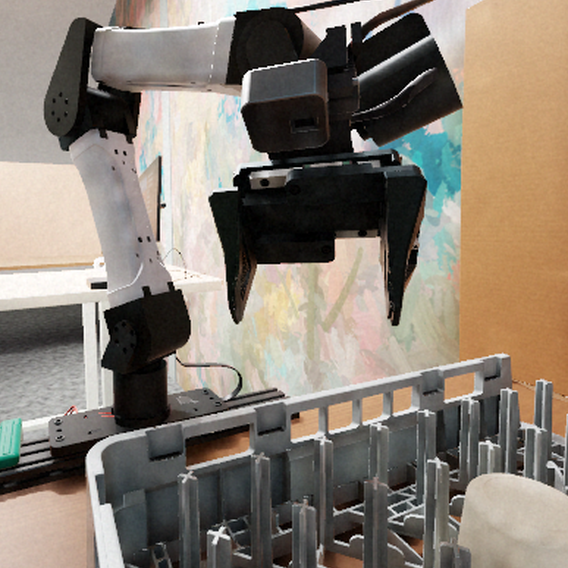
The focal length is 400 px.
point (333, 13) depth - 1.019 meters
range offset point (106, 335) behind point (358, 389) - 1.036 meters
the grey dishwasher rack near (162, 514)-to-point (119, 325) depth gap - 0.080 meters
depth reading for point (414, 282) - 0.906 meters
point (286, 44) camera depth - 0.285 meters
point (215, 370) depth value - 1.981 meters
